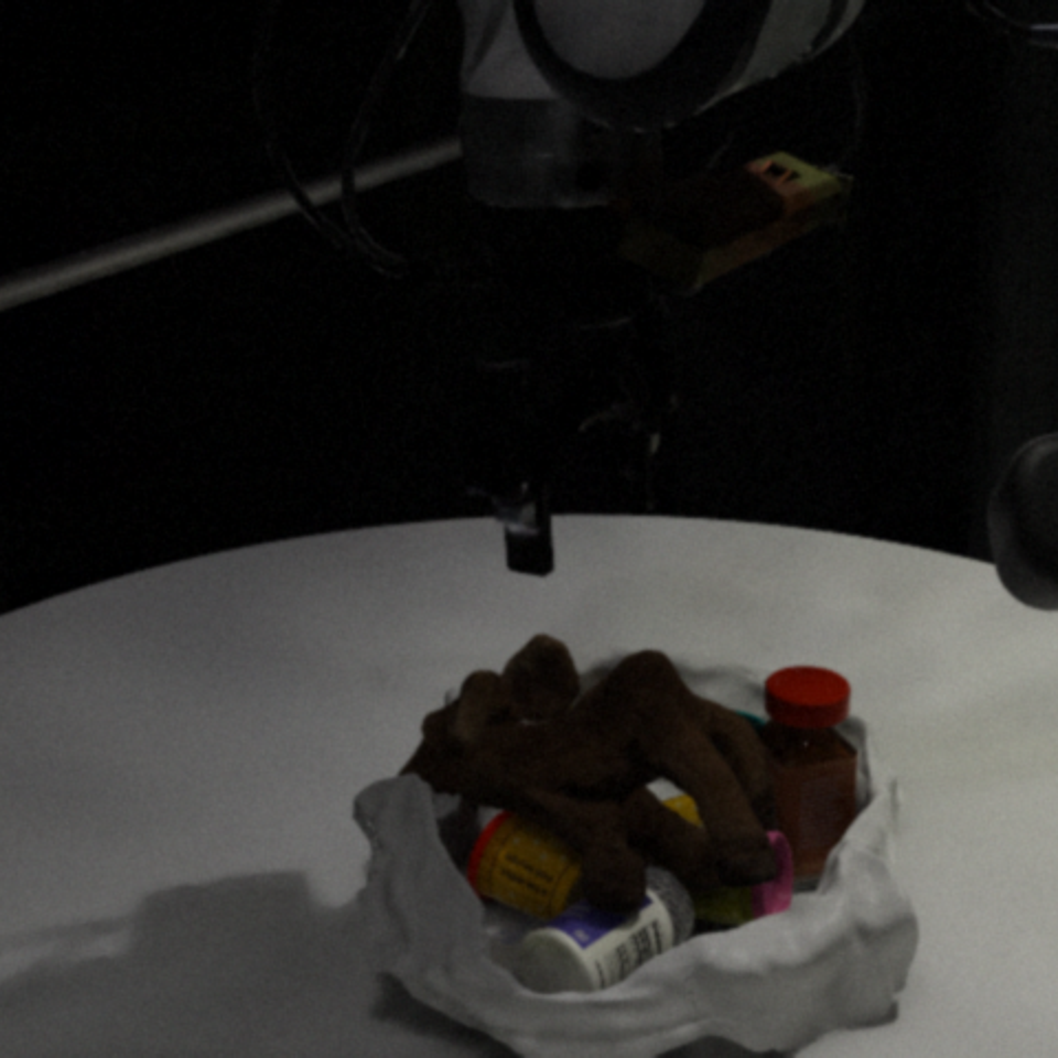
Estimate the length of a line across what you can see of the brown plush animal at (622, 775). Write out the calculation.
Real size ≈ 18.1 cm
Endpoints: (470, 672), (775, 879)
Size in the image = sqrt((775 - 470)^2 + (879 - 672)^2) = 369 px
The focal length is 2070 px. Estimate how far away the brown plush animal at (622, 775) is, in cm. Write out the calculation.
Depth = focal length * real size / size in the image = 2070 * 18.1 / 369 = 101.5 cm
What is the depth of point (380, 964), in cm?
95.7
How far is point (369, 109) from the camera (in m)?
0.889
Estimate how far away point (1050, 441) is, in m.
0.385
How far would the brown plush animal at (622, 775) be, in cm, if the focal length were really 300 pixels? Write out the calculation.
Depth = focal length * real size / size in the image = 300 * 18.1 / 369 = 14.7 cm
